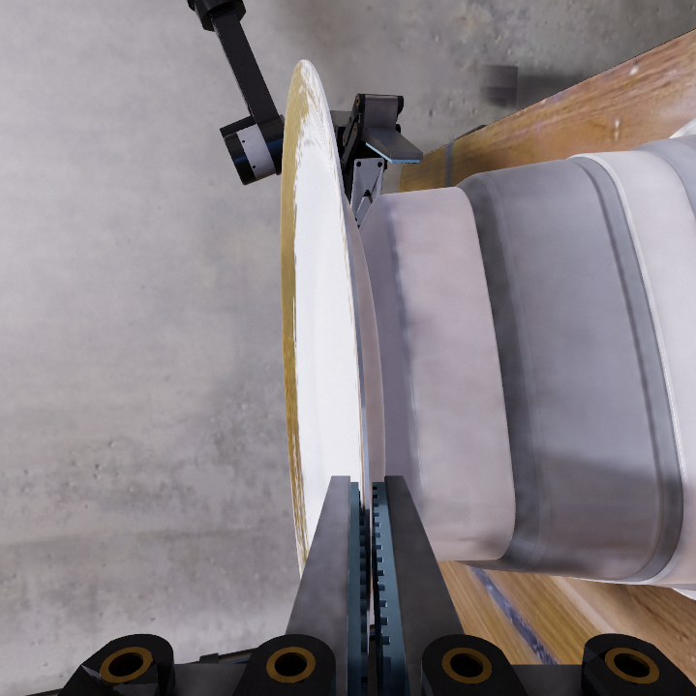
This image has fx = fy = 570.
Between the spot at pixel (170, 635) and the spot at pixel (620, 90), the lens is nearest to the spot at pixel (620, 90).
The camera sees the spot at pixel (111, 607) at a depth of 95.4 centimeters.
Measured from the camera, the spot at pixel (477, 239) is 20.3 centimeters away.
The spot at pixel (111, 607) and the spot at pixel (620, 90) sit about 101.6 centimeters from each other.
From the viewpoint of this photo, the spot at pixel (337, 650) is 7.9 centimeters away.
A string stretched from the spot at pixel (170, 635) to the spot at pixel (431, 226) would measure 100.5 centimeters.
